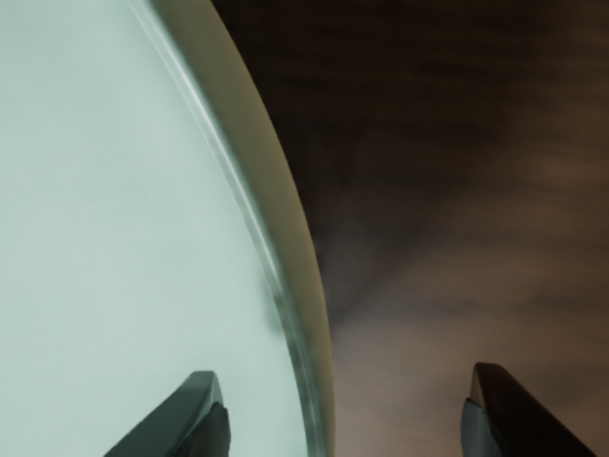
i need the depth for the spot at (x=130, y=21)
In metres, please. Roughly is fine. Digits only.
0.09
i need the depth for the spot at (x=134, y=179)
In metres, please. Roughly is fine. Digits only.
0.10
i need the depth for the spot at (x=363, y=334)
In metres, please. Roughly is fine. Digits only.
0.15
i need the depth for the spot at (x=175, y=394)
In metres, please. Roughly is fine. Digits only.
0.09
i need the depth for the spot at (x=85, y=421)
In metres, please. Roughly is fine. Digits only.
0.13
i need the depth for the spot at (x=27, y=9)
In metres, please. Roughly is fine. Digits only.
0.10
